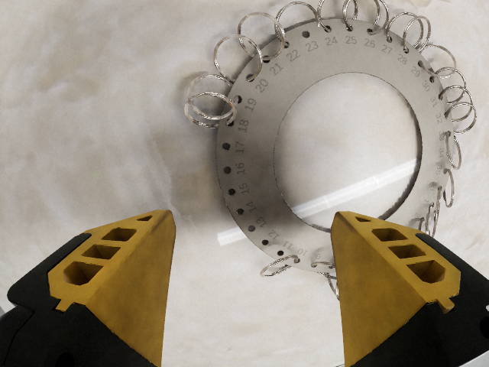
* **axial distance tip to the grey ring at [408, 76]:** 4 centimeters
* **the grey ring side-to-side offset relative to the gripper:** 8 centimeters to the right
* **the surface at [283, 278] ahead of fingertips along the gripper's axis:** 1 centimeter
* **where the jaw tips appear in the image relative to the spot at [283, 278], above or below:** above
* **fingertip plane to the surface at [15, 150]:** 3 centimeters
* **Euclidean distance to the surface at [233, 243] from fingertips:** 4 centimeters
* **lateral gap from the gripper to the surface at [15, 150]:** 16 centimeters to the left
